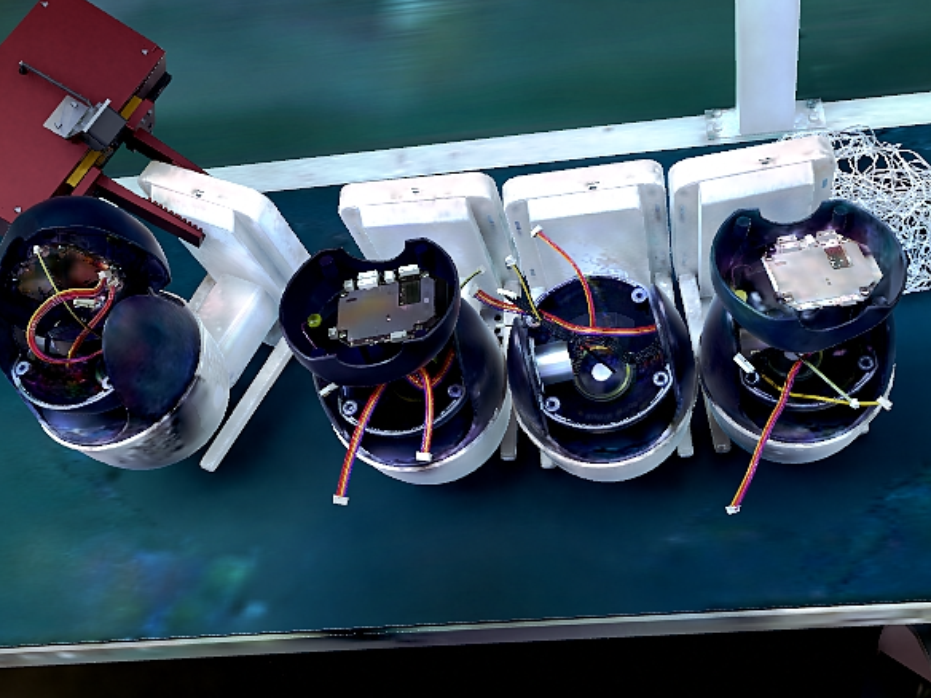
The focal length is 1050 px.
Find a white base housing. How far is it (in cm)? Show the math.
Location: (584, 254)
Endpoints: (555, 172), (610, 481)
Size in the image = √((610 - 555)² + (481 - 172)²) = 314 px
Actual size ≈ 20.5 cm
Depth = focal length × actual size / size in the image = 1050 × 20.5 / 314 = 68.6 cm
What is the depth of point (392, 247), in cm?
73.8
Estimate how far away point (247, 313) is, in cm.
76.6
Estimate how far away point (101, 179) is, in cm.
70.4
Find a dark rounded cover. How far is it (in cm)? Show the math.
Location: (389, 298)
Endpoints: (279, 325), (460, 304)
Size in the image = √((460 - 279)² + (325 - 304)²) = 182 px
Actual size ≈ 10.6 cm
Depth = focal length × actual size / size in the image = 1050 × 10.6 / 182 = 61.2 cm
